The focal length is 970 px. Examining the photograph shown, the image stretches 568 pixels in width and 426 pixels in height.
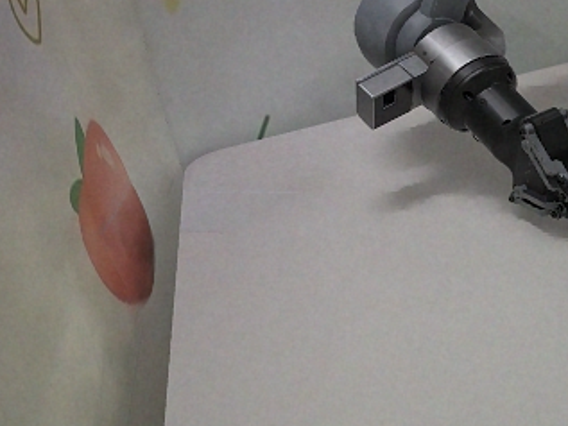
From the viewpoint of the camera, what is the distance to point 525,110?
74.7 centimetres

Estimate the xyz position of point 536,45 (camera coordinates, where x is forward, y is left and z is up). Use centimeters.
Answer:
(105.7, -27.9, 18.5)

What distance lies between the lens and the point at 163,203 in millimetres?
994

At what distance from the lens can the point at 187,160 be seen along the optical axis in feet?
3.43

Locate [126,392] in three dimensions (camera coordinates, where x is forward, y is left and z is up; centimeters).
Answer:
(75.8, 12.1, -13.7)

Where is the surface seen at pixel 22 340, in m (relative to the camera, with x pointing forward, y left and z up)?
(0.579, 0.153, -0.074)

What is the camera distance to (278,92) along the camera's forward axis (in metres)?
1.04

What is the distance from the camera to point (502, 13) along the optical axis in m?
1.04

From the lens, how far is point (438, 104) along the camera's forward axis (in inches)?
31.01

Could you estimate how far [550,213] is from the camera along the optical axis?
0.73 m

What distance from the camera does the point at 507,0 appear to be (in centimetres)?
103.1

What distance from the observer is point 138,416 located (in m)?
0.78
